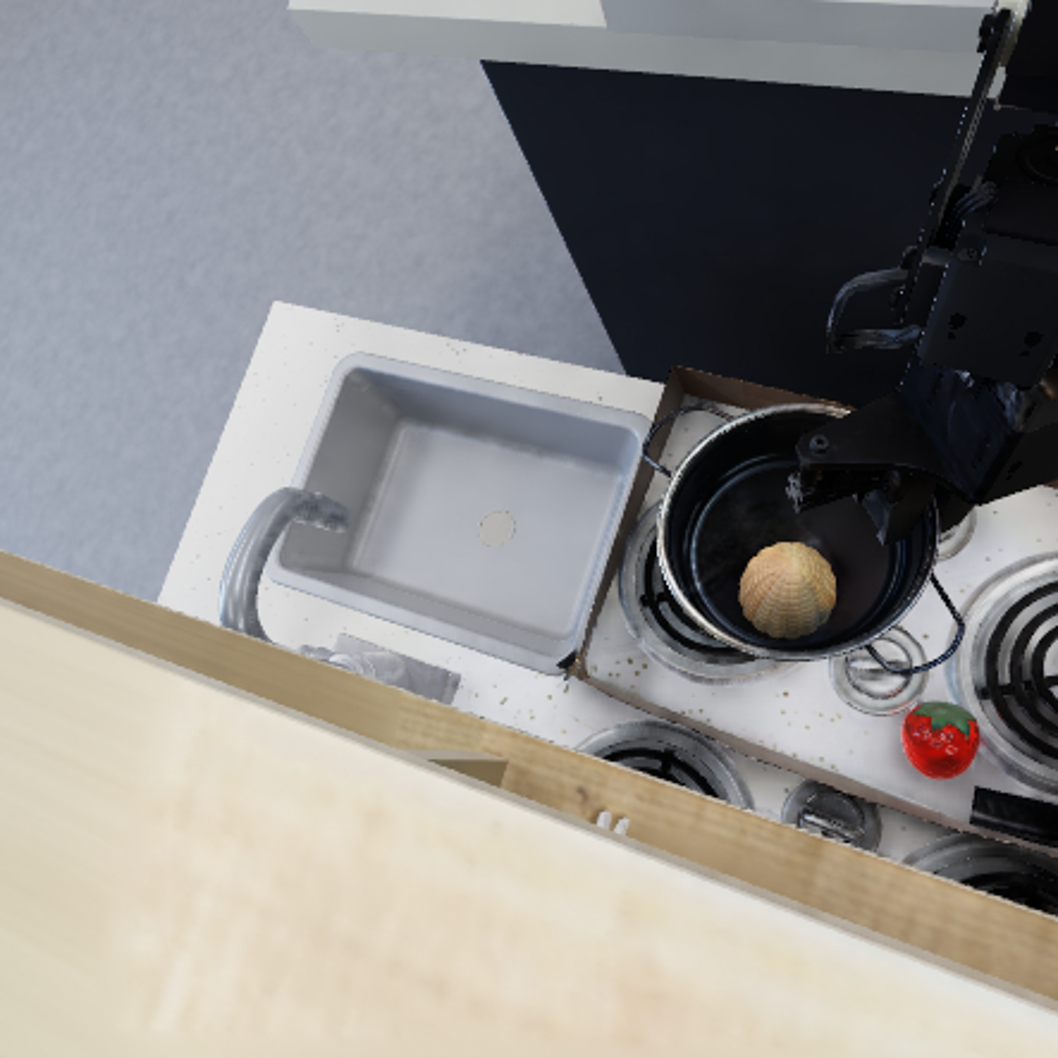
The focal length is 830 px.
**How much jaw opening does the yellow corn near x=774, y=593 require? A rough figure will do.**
3 centimetres

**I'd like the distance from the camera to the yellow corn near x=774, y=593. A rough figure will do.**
29 centimetres

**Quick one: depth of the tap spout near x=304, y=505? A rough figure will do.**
45 centimetres

